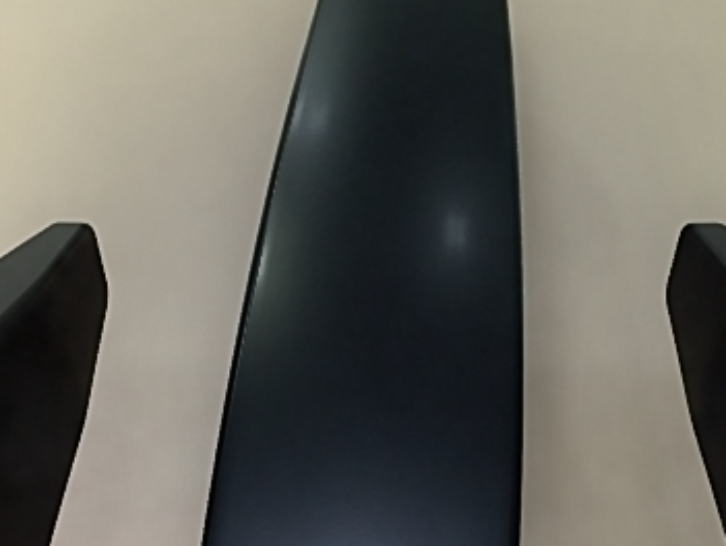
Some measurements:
Depth estimate for pixel (x=230, y=404), please. Reply in plain English.
Answer:
Around 0.070 m.
Determine whether the black stapler seen at (x=325, y=396) is positioned farther from the camera than pixel (x=69, y=98).
Answer:
No
In this picture, how far from the camera is pixel (x=433, y=98)? Reply in plain English.
Answer:
Estimated at 0.091 m.
How far apart are pixel (x=433, y=98) and the black stapler seen at (x=325, y=396) in real space, point to point? Reply in plain English.
Answer:
Approximately 0.040 m.
Which one is closer to the lens, pixel (x=586, y=185) or pixel (x=414, y=487), in this image? Reply in plain English.
Answer:
Looks like pixel (x=414, y=487).
How far is pixel (x=5, y=25) from where the picture was taken? Reply in plain English.
Answer:
Somewhere near 0.161 m.
please estimate depth for pixel (x=518, y=466)
Reply in plain English.
Answer:
I'd say 0.067 m.
